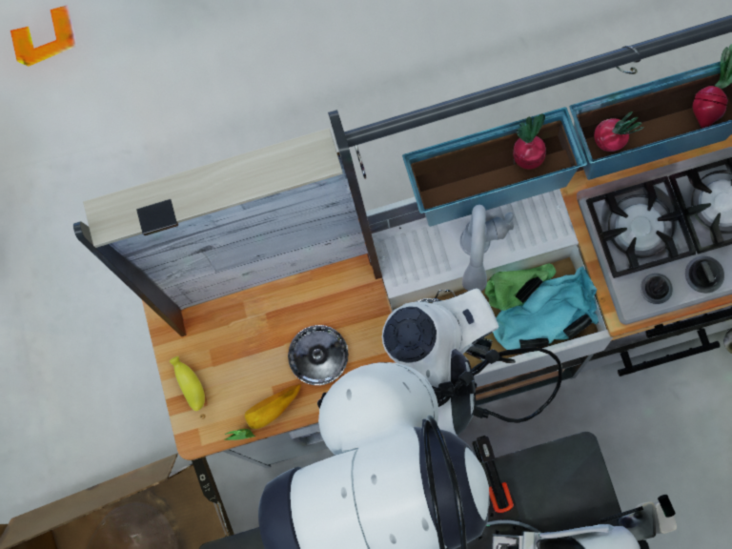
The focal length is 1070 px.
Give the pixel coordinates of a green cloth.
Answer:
(521, 282)

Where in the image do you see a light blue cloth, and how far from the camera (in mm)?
[537, 317], 1785 mm

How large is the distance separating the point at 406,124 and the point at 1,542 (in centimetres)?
118.8

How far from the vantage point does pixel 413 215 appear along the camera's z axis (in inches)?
69.03

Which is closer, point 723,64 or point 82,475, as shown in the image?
point 723,64

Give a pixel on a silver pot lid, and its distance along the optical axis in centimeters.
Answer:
[311, 351], 173.8 centimeters

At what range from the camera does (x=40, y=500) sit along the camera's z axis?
229.6cm

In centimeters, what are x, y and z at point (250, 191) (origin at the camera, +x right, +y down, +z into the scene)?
(-14.3, -10.3, 132.2)

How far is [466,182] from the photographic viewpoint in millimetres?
1665

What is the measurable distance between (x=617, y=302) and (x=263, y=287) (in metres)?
0.577

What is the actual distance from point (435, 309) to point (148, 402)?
1.147 m

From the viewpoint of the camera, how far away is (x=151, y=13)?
8.388 feet

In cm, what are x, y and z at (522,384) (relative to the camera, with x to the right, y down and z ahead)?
(32.2, 22.6, 219.4)

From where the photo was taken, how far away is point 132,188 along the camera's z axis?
133.3 cm

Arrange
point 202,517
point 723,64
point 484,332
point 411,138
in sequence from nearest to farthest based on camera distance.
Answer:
point 484,332 < point 723,64 < point 202,517 < point 411,138

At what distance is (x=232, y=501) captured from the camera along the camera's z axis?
2.263 meters

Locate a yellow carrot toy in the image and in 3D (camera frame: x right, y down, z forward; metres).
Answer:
(254, 417), at (-0.176, 0.226, 1.684)

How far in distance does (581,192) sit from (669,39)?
50.4 centimetres

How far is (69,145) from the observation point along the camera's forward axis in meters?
2.491

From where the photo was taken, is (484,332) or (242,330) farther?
(242,330)

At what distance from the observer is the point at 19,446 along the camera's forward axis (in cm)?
232.9
